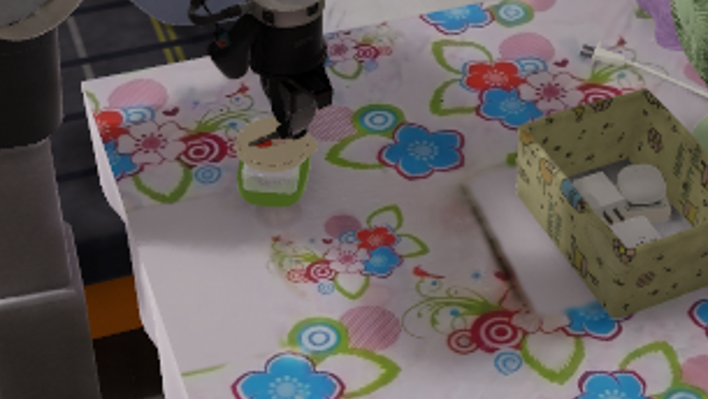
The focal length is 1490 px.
the cartoon fabric storage box at 609,135 → pixel 1,49 length - 0.6 m.
the cartoon fabric storage box at 609,135 depth (from camera) - 1.6 m.
depth reading for pixel 156,383 - 2.2 m.
camera depth of pixel 695,31 - 1.5 m.
distance from camera to pixel 45,100 - 1.4 m.
pixel 548,151 camera range - 1.6 m.
measured distance pixel 300,80 to pixel 695,31 - 0.4 m.
true distance pixel 272,165 to pixel 156,383 - 0.8 m.
